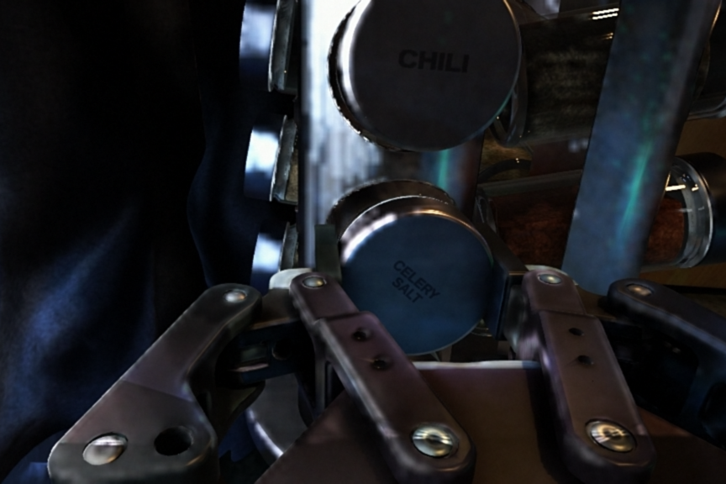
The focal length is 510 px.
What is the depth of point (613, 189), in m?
0.17
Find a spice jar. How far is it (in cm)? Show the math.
Location: (708, 203)
Edge pixels: (693, 152), (693, 266)
Size in pixels = 266 − 152 = 114 px
Real size ≈ 4.3 cm
Depth = focal length × real size ÷ size in pixels = 510 × 4.3 ÷ 114 = 19.2 cm
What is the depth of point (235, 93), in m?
0.34
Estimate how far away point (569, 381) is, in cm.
8.4
